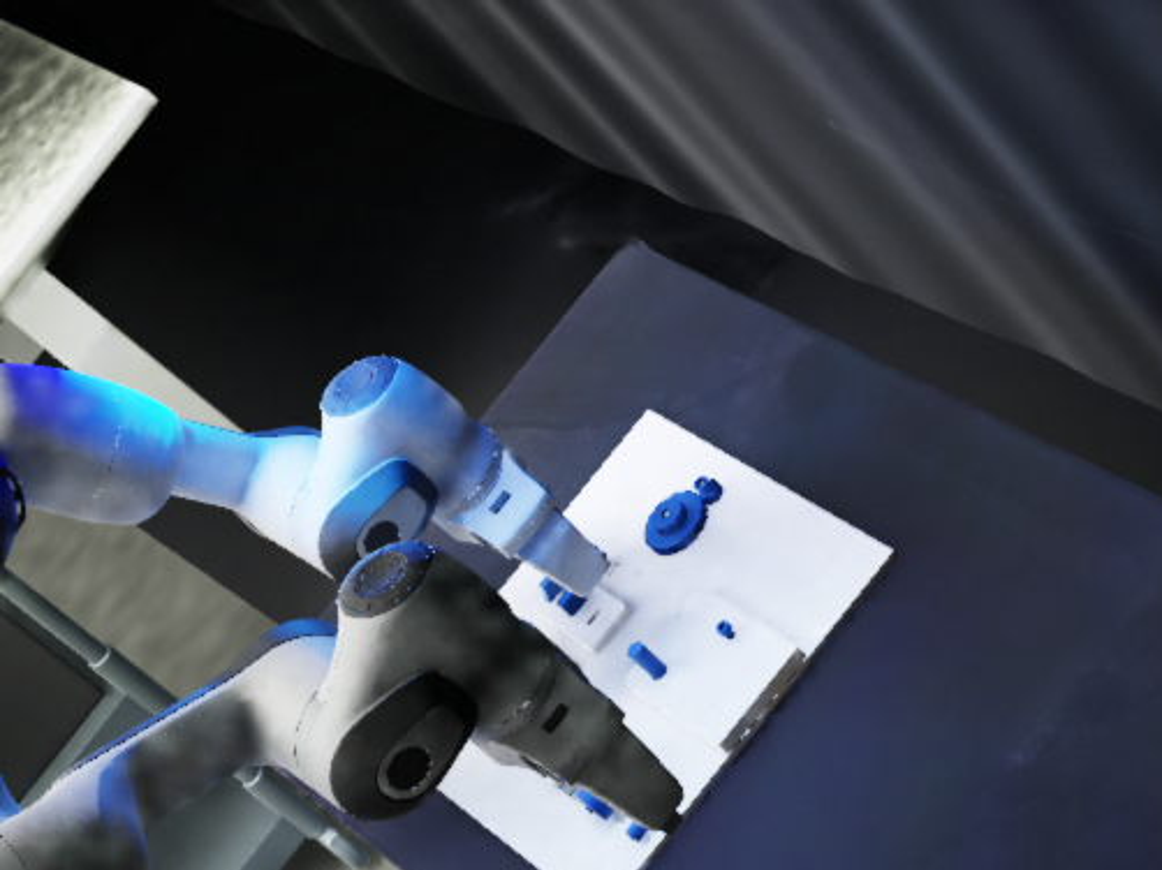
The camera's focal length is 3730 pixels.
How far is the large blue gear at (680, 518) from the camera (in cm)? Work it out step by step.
True span ~ 5.9 cm
Edges: (651, 548), (700, 499)
Apparent span = sqrt((700 - 651)**2 + (548 - 499)**2) = 69 px
Distance = focal length * true span / apparent span = 3730 * 5.9 / 69 = 318.9 cm
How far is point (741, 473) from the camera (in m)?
3.24
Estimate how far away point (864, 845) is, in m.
2.90
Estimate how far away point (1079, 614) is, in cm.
291.2
